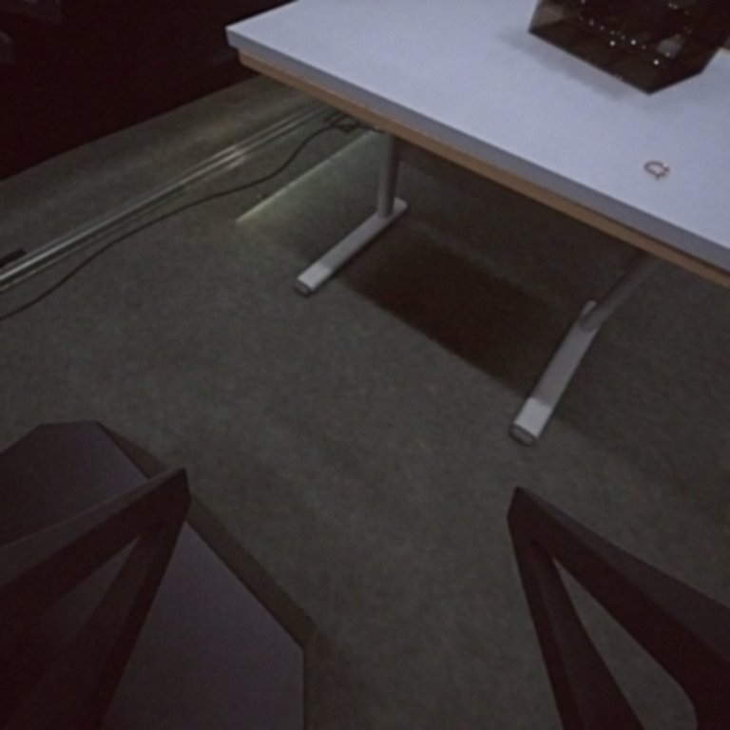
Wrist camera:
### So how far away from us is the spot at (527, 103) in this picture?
That's 48.4 centimeters.

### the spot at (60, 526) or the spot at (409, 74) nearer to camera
The spot at (60, 526) is in front.

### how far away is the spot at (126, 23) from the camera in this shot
That's 104.8 centimeters.

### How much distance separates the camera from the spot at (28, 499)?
54.4 centimeters.

